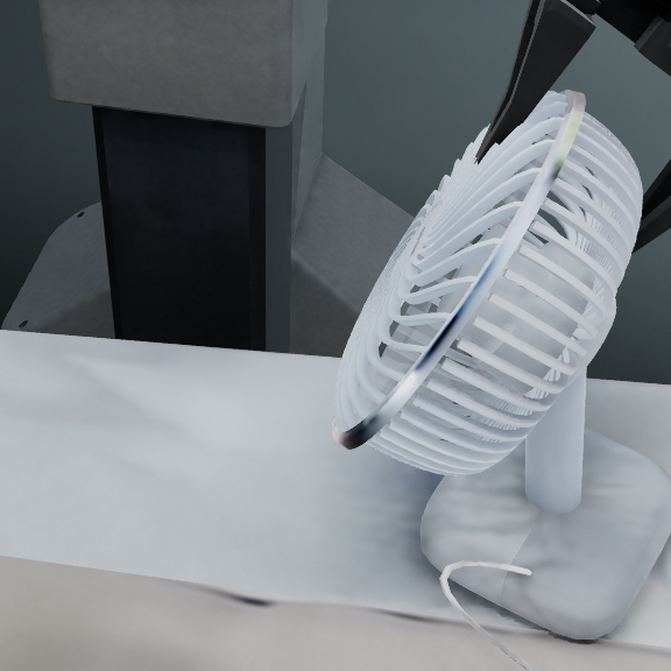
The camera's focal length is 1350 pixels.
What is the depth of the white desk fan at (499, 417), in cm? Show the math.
Real span ≈ 20.8 cm
Endpoints: (467, 146), (524, 618)
Span in pixels = √((524 - 467)² + (618 - 146)²) = 475 px
Distance = focal length × real span / span in pixels = 1350 × 20.8 / 475 = 59.1 cm
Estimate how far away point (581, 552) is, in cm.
59.6
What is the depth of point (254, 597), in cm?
60.4
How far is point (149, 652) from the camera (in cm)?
58.0
